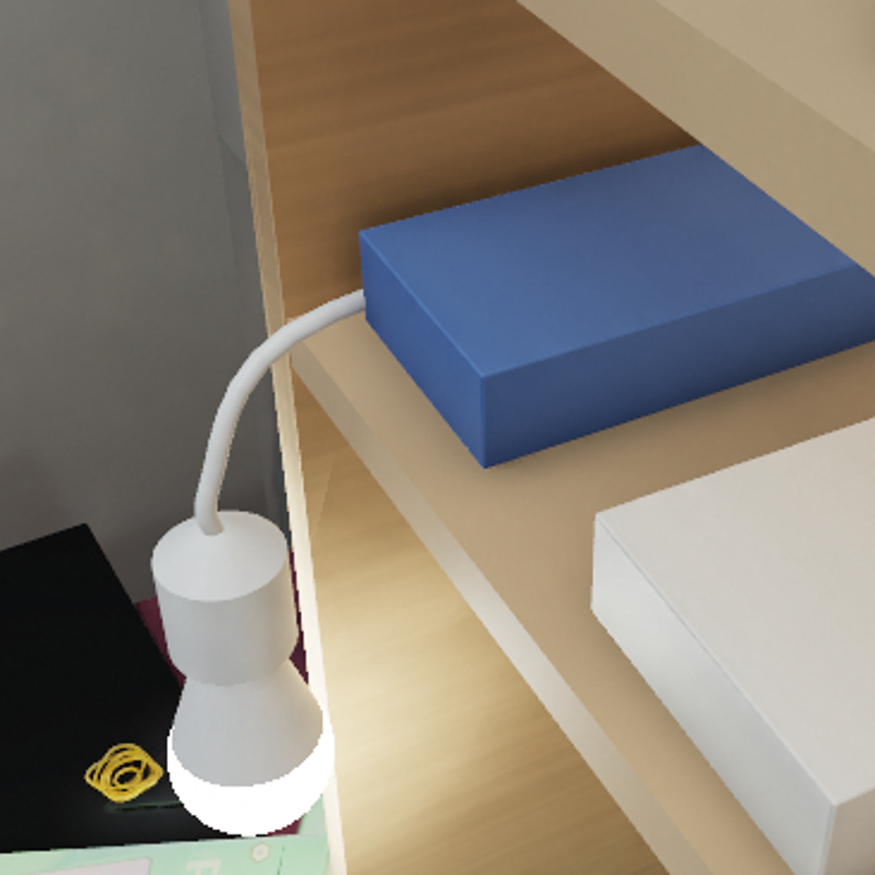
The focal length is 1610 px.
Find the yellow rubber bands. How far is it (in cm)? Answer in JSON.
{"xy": [137, 754], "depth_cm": 92.1}
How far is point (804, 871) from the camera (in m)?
0.300
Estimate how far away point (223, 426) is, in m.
0.432
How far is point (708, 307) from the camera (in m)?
0.403
